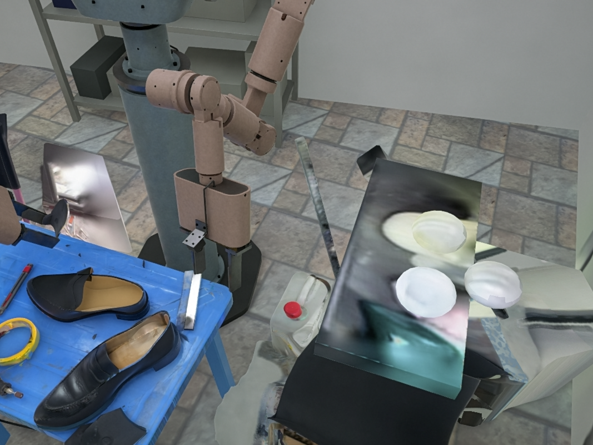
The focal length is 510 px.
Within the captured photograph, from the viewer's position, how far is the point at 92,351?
99.9 cm

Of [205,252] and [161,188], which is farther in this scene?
[205,252]

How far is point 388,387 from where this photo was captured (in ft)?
3.79

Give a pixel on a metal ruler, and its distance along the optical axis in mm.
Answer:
(189, 276), 1194 mm

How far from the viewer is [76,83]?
2.38 metres

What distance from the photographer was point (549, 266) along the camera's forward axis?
147.0 centimetres

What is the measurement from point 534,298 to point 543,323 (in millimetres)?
84

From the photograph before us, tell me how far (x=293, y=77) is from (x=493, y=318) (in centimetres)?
163.5

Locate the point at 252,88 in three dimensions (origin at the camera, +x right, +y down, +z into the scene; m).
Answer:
(-0.087, -0.266, 1.011)

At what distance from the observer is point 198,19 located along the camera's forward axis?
2.08 m

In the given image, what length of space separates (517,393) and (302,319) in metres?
0.58

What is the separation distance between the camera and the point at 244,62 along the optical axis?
7.706 feet

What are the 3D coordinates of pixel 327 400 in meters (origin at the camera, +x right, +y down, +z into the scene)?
(0.070, 0.401, 1.144)

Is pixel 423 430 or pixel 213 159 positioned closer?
pixel 213 159

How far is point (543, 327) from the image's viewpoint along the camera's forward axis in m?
1.30

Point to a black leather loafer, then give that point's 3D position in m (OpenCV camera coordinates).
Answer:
(82, 383), at (-0.399, 0.300, 0.953)

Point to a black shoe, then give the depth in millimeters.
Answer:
[105,290], 1135 millimeters

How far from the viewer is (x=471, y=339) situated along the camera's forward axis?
1.30 metres

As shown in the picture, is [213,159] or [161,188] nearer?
[213,159]

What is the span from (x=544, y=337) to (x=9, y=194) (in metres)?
1.28
